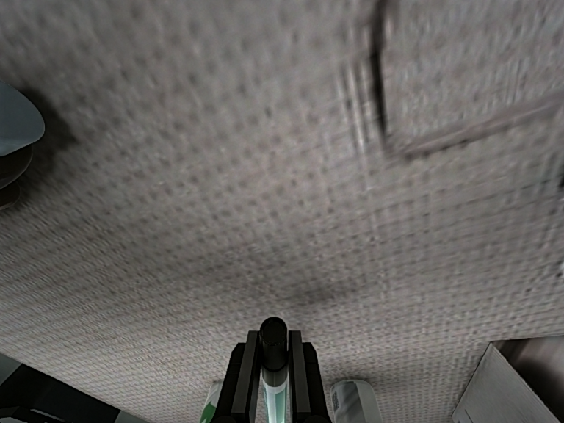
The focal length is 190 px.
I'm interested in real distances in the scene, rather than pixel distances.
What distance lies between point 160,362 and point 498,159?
302 mm

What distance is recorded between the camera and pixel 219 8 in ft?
0.21

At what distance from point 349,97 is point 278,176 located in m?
0.04

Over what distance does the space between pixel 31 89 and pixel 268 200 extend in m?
0.11

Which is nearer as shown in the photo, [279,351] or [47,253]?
[279,351]

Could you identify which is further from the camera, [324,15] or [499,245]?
[499,245]

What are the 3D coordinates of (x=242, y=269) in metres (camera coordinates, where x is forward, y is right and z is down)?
(0.127, -0.026, 0.038)

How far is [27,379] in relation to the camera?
32.5cm

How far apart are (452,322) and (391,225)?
0.12 meters

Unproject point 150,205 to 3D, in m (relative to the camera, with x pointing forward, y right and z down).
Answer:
(0.103, -0.070, -0.003)

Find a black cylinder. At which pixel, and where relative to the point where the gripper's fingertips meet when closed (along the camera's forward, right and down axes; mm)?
(274, 347), offset (-13, 0, -13)

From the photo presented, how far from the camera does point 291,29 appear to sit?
0.07 m

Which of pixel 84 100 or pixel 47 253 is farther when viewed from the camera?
pixel 47 253

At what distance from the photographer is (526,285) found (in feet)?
0.43

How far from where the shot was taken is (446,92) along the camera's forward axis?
7.6 centimetres

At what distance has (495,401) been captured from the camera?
0.583 feet

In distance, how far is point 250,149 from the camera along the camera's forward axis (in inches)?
3.47

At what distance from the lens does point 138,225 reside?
110 mm
